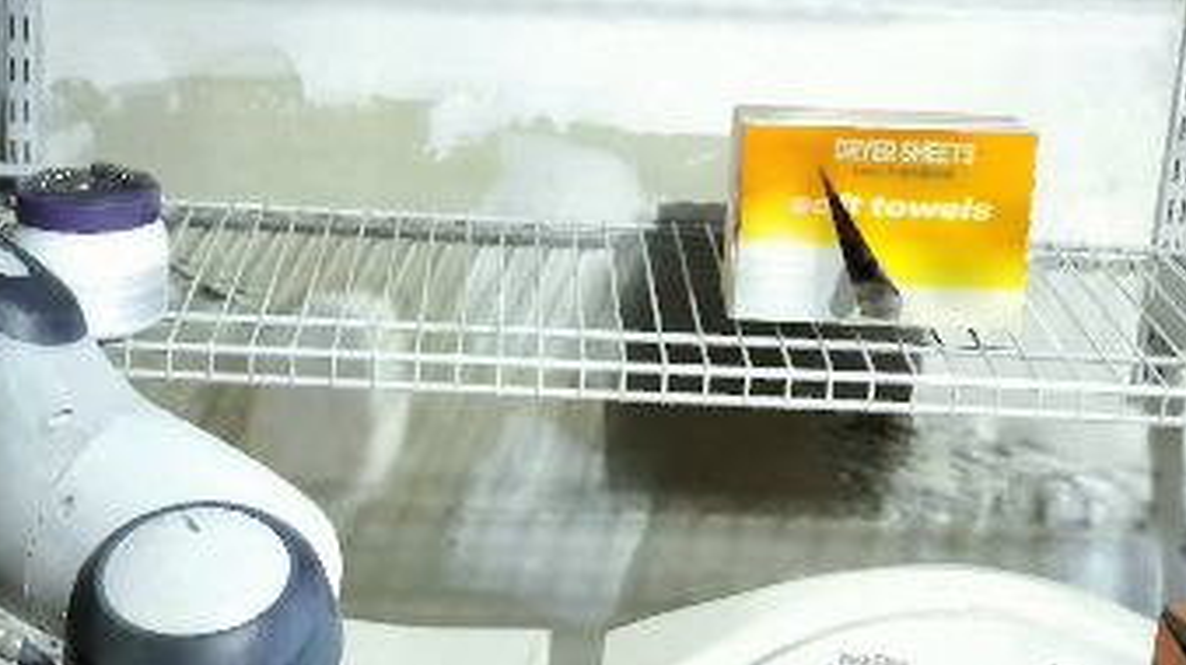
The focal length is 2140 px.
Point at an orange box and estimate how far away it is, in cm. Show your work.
Location: (886, 190)
Opposite edges: (728, 210), (1031, 223)
Span in the image = sqrt((1031 - 728)^2 + (223 - 210)^2) = 303 px
True span ≈ 18.4 cm
Depth = focal length * true span / span in the image = 2140 * 18.4 / 303 = 130.0 cm
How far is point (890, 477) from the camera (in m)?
1.68
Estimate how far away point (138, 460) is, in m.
0.91
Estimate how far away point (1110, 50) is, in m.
1.58
